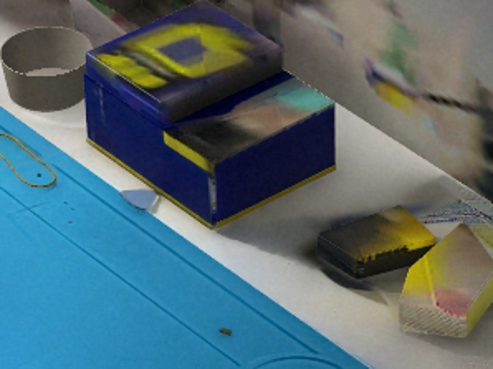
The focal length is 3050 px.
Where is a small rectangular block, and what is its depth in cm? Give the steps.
Pixel: (386, 247)
Edges: (327, 262), (424, 228)
Apparent span = √((424 - 327)² + (262 - 228)²) = 103 px
Real span ≈ 7.7 cm
Depth = focal length · real span / apparent span = 3050 · 7.7 / 103 = 228.0 cm
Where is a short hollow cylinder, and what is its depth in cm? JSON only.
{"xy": [57, 55], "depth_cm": 255.2}
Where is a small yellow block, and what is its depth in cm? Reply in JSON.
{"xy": [435, 300], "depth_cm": 222.9}
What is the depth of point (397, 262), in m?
2.300
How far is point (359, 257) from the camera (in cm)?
228.8
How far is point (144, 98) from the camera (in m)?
2.370
